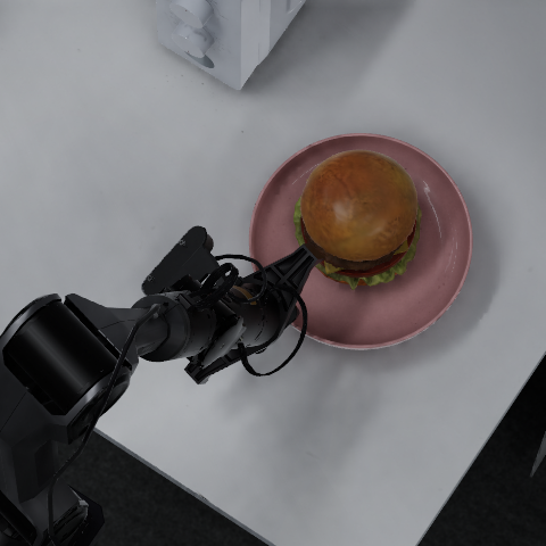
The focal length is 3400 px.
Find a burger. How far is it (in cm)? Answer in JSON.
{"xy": [342, 211], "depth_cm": 309.5}
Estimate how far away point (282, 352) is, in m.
3.186
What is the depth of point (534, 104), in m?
3.251
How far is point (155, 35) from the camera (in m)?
3.285
